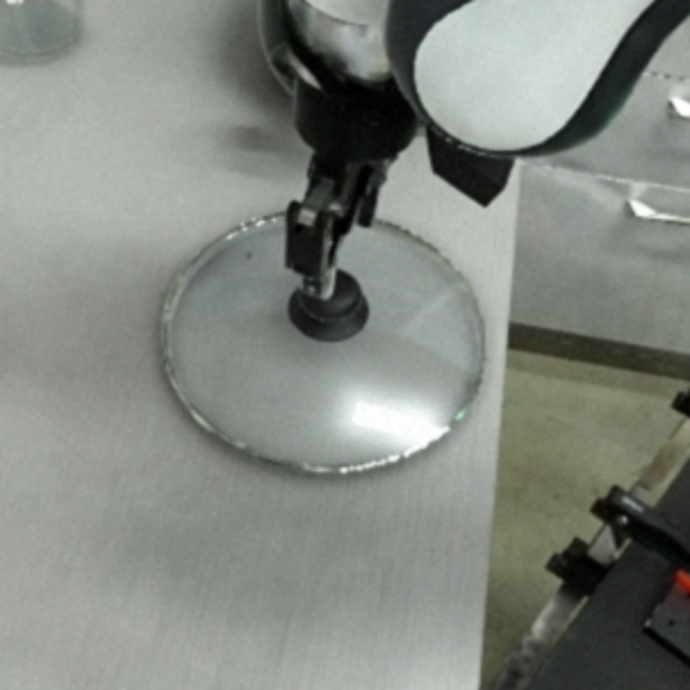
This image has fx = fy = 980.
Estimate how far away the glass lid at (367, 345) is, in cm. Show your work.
True size ≈ 24.3 cm
Edges: (161, 336), (487, 351)
Size in the image = √((487 − 161)² + (351 − 336)²) = 326 px
Distance = focal length × true size ÷ size in the image = 980 × 24.3 ÷ 326 = 73.0 cm
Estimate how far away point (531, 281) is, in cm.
169.5
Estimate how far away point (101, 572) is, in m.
0.628
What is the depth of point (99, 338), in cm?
73.8
